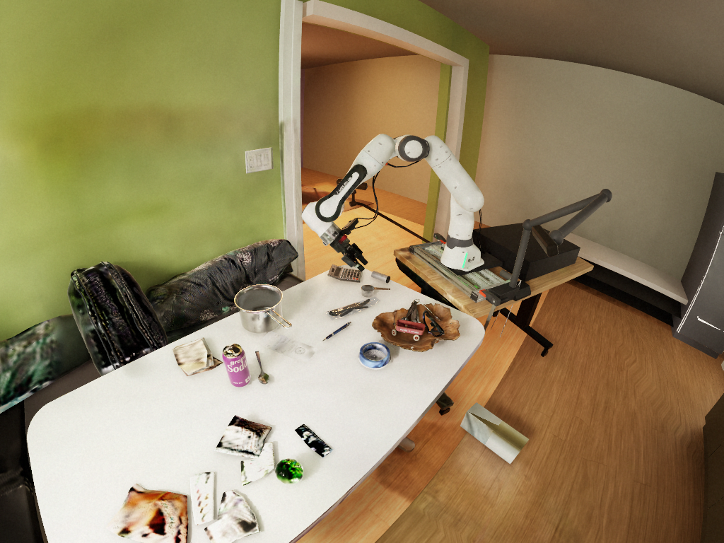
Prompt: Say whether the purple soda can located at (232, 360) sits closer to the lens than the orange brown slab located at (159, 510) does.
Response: no

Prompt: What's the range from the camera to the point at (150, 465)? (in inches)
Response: 21.9 inches

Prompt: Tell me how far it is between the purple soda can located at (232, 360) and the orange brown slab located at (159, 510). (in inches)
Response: 17.3 inches

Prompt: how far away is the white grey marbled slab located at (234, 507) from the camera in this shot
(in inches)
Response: 20.1 inches

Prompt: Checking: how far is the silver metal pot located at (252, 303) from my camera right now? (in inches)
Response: 45.1 inches

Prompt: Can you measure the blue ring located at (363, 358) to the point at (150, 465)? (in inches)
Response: 26.6 inches

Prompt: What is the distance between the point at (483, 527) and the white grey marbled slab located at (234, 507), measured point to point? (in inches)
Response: 44.8 inches

